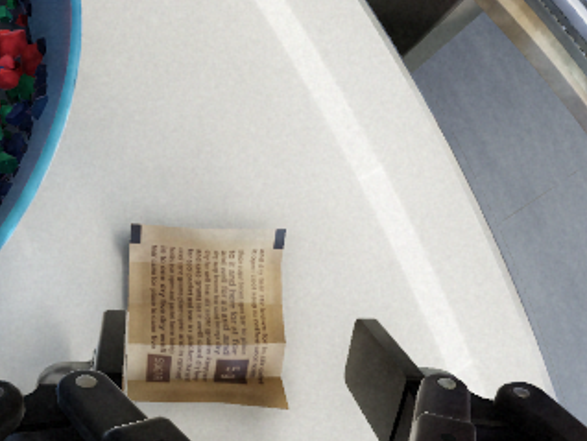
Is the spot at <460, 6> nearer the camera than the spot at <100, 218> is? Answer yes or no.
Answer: no
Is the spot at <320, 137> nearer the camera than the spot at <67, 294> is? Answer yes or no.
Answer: no
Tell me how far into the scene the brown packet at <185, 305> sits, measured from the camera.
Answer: 7.1 in
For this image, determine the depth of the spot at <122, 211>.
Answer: 7.3 in
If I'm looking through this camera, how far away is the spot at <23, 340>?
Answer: 6.6 in
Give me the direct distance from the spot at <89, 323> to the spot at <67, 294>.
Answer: 0.5 in
